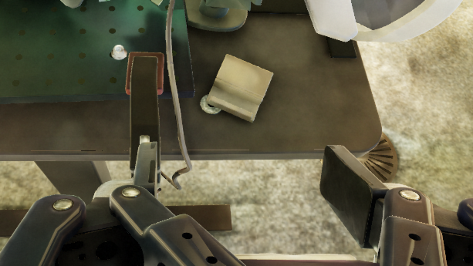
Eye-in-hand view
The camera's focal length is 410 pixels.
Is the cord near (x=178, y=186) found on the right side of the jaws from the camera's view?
No.
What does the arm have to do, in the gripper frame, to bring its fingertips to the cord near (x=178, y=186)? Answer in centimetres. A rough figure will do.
The fingertips will meet the cord near (x=178, y=186) after a gripper-frame move of 2 centimetres to the left, 13 centimetres down and 22 centimetres forward.
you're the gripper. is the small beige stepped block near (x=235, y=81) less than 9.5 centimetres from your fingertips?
No.
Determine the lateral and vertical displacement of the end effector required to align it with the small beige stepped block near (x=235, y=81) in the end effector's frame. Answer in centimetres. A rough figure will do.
The alignment correction needed for the small beige stepped block near (x=235, y=81) in the gripper's own frame is 3 centimetres to the right and 1 centimetre down.
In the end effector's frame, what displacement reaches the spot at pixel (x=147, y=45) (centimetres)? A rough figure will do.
About 4 centimetres to the left, 2 centimetres up and 20 centimetres forward.
